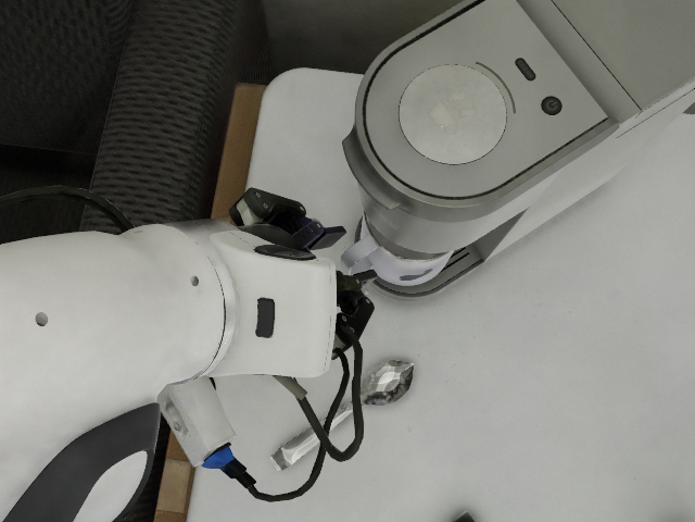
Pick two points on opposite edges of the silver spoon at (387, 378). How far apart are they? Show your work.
Real size ≈ 4.0 cm
Edge pixels: (387, 361), (387, 404)
Apparent size = 404 - 361 = 43 px
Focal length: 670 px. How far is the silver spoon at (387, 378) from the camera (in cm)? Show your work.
Depth = focal length · real size / apparent size = 670 · 4.0 / 43 = 62.3 cm
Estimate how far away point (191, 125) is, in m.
0.770
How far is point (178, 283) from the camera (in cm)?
32.6
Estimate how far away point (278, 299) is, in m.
0.352
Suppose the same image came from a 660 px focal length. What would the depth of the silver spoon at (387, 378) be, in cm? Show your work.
Depth = focal length · real size / apparent size = 660 · 4.0 / 43 = 61.4 cm
